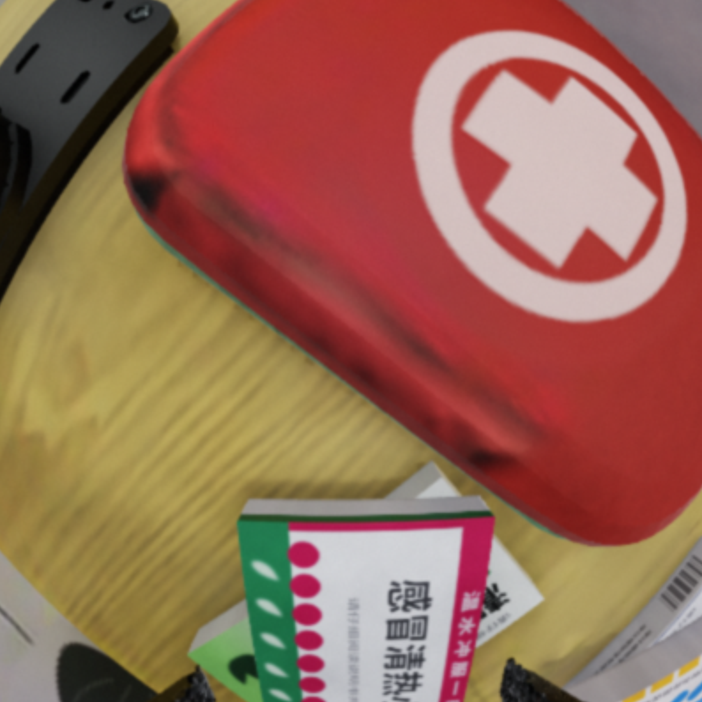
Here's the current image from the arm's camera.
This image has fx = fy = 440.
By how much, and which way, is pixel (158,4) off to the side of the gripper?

73 millimeters to the left.

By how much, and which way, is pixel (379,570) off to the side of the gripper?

6 millimeters to the right.

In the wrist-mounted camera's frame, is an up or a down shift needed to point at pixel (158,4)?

Up.

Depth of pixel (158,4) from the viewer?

Around 106 millimeters.

